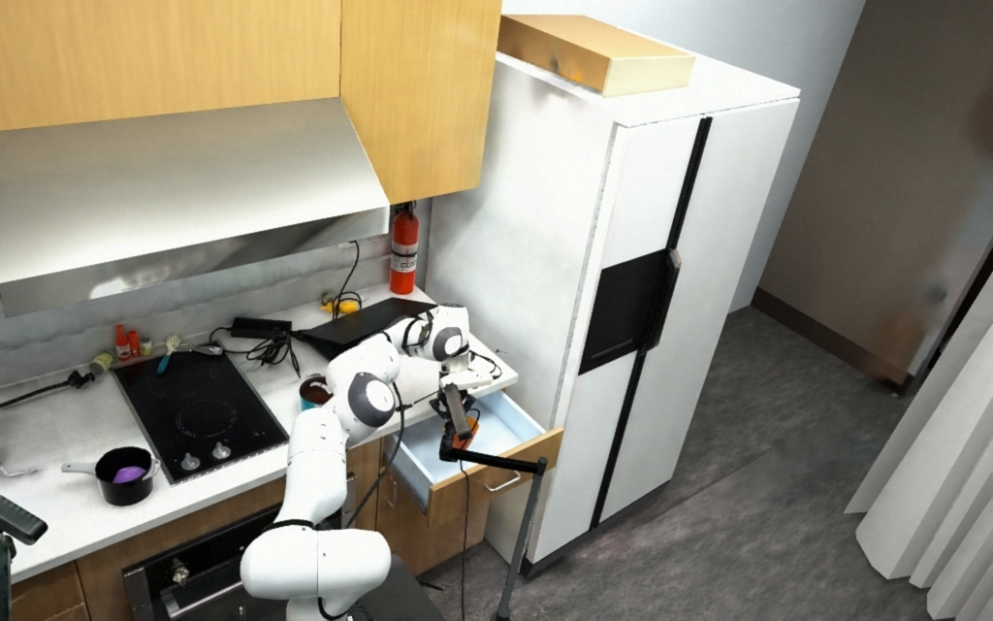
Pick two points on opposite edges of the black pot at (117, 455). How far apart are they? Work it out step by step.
Physical size ≈ 12.8 cm
Edge pixels: (106, 452), (122, 506)
Apparent size = √((122 − 106)² + (506 − 452)²) = 56 px
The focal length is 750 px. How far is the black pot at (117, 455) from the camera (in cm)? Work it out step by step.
Distance = focal length × physical size / apparent size = 750 × 12.8 / 56 = 171.4 cm
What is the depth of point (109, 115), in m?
1.453
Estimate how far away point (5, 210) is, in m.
1.305
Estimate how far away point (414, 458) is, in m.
2.017
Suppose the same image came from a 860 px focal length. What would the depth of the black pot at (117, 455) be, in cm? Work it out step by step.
Distance = focal length × physical size / apparent size = 860 × 12.8 / 56 = 196.6 cm
